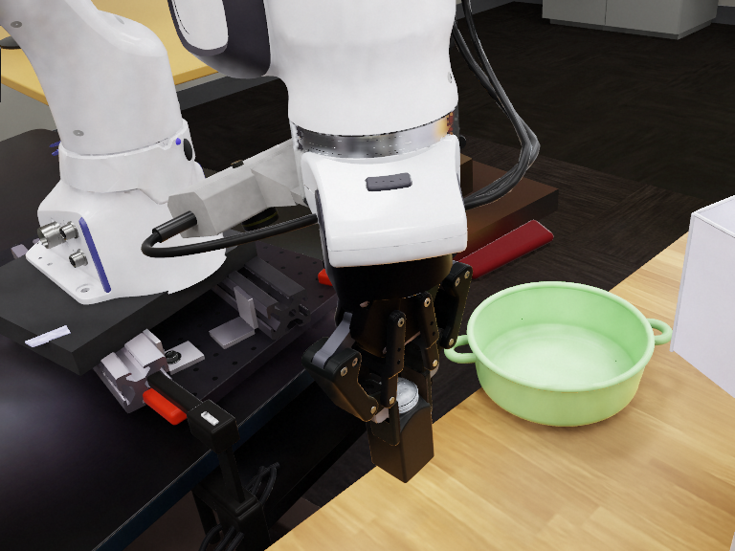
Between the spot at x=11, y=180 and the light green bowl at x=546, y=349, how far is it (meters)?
0.930 m
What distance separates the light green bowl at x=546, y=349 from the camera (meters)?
0.684 m
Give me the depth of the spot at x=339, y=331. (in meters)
0.416 m
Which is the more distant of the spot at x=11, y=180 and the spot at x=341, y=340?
the spot at x=11, y=180
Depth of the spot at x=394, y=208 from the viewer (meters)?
0.324 m
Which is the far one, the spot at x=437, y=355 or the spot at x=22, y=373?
the spot at x=22, y=373
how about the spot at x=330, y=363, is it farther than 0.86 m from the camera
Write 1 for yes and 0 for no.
0
